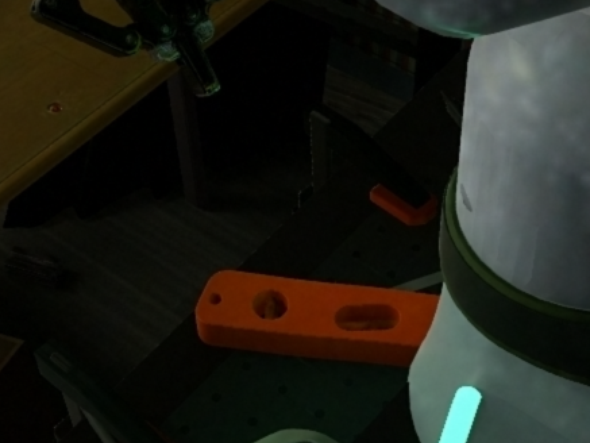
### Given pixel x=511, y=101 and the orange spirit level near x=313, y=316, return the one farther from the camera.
the orange spirit level near x=313, y=316

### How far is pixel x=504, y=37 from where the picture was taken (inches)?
approximately 15.8 inches

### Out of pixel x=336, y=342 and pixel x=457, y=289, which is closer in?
pixel x=457, y=289

